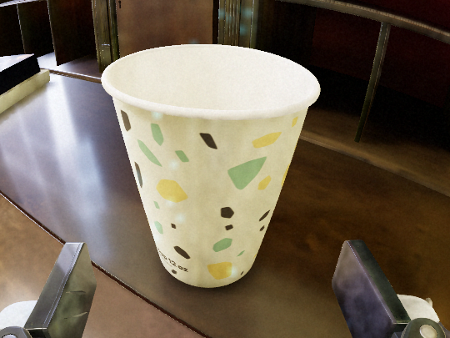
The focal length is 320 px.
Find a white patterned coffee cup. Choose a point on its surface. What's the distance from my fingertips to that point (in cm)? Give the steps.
Where the fingertips would meet: pixel (215, 242), depth: about 11.6 cm
White patterned coffee cup: pixel (219, 198), depth: about 12.0 cm
Ahead = object depth - fingertip depth = 12.0 - 11.6 = 0.4 cm
Right of the fingertips: about 0.2 cm
Down from the fingertips: about -1.6 cm
Total distance = sqrt(ahead^2 + right^2 + down^2) = sqrt(0.4^2 + 0.2^2 + (-1.6)^2) = 1.7 cm
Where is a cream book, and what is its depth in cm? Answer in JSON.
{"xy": [20, 91], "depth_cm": 38.8}
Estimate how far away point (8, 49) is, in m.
0.60
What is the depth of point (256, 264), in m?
0.19
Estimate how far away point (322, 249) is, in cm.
19.5
